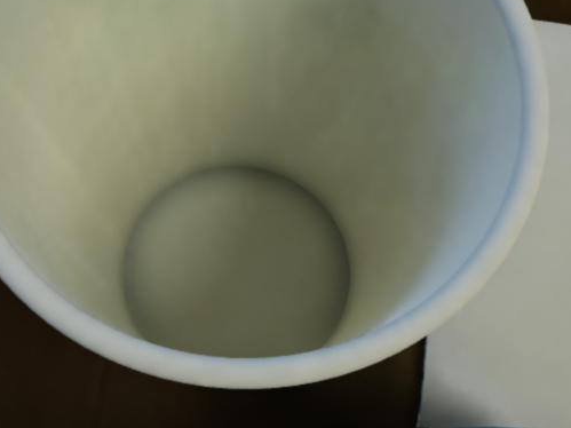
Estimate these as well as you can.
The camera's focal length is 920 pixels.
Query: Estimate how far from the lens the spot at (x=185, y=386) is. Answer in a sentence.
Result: That's 0.231 metres.
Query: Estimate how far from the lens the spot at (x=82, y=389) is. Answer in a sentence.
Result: That's 0.229 metres.
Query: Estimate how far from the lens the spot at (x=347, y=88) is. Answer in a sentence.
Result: That's 0.194 metres.
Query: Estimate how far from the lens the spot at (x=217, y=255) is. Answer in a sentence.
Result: That's 0.235 metres.
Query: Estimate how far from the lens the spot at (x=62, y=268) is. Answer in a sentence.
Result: That's 0.161 metres.
